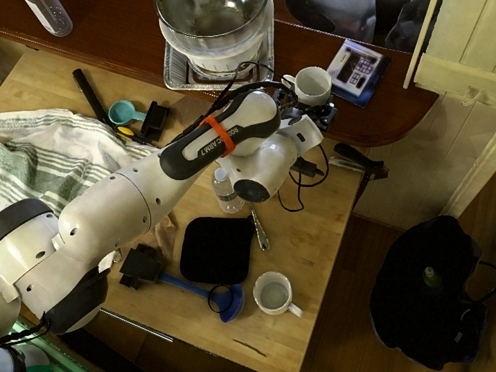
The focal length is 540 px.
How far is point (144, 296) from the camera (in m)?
1.270
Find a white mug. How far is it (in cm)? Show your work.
Location: (276, 294)
Edges: (259, 306), (291, 291)
Apparent span = √((291 - 259)² + (306 - 291)²) = 35 px
True span ≈ 7.5 cm
Distance from the camera = focal length · true span / apparent span = 540 · 7.5 / 35 = 115.7 cm
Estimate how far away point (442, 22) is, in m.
1.092
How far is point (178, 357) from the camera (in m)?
2.051
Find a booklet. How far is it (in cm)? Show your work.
Location: (357, 77)
Edges: (331, 61), (378, 84)
Apparent span = √((378 - 331)² + (84 - 61)²) = 52 px
True span ≈ 13.0 cm
Distance from the camera = focal length · true span / apparent span = 540 · 13.0 / 52 = 135.0 cm
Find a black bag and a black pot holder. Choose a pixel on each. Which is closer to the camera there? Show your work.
Black bag: at (436, 327), depth ≈ 188.2 cm
Black pot holder: at (206, 243), depth ≈ 131.2 cm
Compare the depths: 131.2 < 188.2
Closer to the camera: black pot holder
